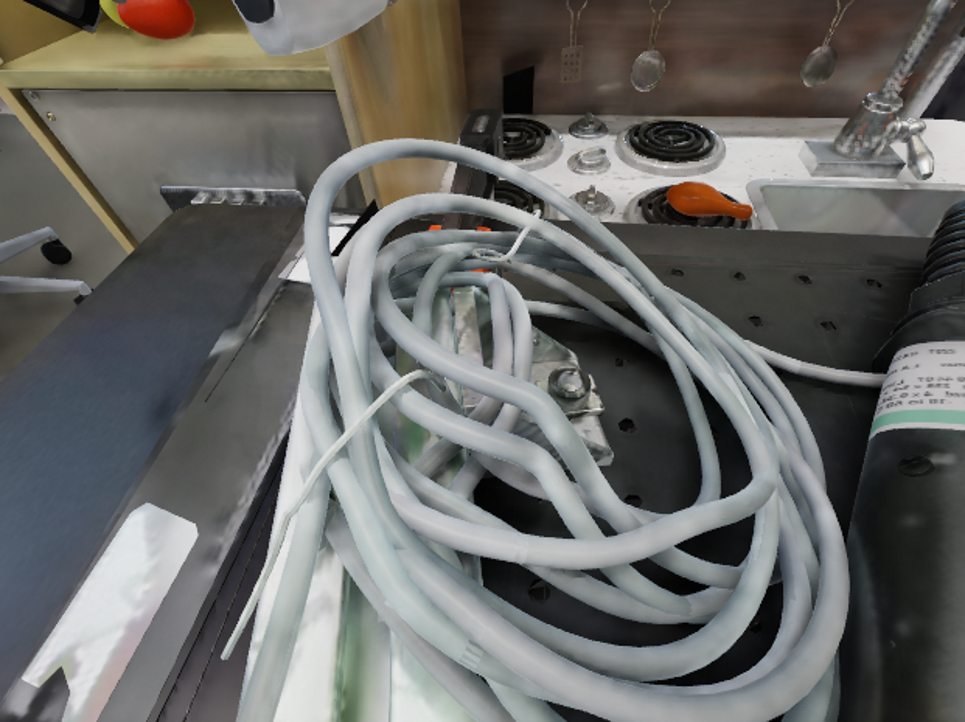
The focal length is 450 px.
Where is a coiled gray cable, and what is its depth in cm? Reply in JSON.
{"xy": [418, 524], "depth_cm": 6.9}
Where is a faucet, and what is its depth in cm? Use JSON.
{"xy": [933, 10], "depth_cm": 41.3}
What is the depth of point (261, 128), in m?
0.334
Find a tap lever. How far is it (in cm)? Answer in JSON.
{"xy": [917, 156], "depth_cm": 47.6}
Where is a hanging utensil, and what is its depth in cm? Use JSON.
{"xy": [827, 56], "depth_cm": 52.0}
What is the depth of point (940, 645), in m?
0.074
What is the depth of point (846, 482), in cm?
12.7
